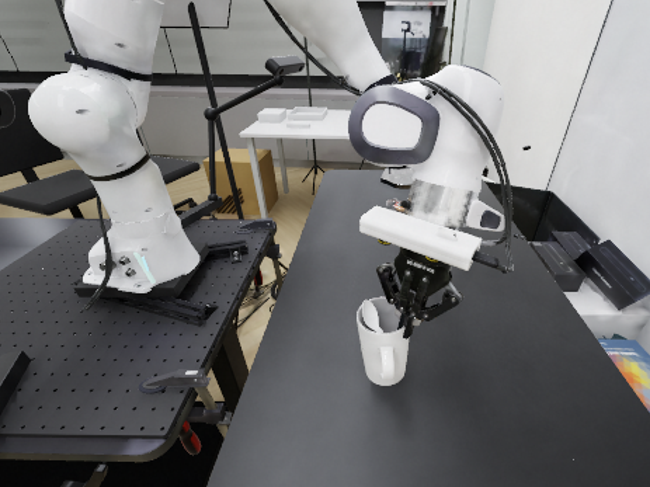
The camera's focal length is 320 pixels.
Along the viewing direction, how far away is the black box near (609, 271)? Estimated at 89.9 cm.
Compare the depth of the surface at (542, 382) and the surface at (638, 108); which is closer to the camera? The surface at (542, 382) is closer to the camera.
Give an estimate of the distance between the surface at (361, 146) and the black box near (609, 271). The distance is about 101.0 cm.
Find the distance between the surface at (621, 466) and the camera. 41.0 cm from the camera.
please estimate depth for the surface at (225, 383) Roughly 91.5 cm from the viewpoint.
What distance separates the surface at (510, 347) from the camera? 60.0 cm, roughly.
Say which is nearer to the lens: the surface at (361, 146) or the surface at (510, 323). Looks like the surface at (361, 146).
